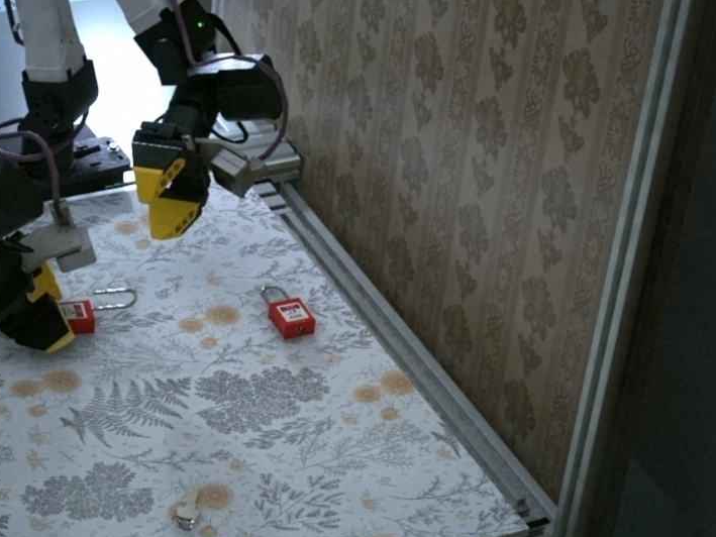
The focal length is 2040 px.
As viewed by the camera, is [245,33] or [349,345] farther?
[245,33]

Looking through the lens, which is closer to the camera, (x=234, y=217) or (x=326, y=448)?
(x=326, y=448)

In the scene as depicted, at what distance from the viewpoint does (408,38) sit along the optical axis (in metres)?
2.293

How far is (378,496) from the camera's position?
2101 mm

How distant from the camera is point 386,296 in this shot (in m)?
2.469

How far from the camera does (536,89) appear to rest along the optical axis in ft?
6.759

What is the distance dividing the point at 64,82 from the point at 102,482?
536 mm

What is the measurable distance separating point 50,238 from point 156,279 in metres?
0.198

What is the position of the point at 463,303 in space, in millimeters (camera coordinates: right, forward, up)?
(118, 2291, -39)

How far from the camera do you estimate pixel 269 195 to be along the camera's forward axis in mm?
2572

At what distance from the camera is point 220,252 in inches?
95.53

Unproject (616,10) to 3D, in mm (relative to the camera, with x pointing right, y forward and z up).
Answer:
(241, 1903, 240)

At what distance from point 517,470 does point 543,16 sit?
50.4cm

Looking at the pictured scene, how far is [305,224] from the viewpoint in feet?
8.449

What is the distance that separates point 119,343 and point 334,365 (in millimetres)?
240

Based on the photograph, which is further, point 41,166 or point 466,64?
point 41,166

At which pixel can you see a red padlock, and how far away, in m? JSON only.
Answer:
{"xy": [285, 318], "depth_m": 2.300}

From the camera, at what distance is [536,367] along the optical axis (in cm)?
216.5
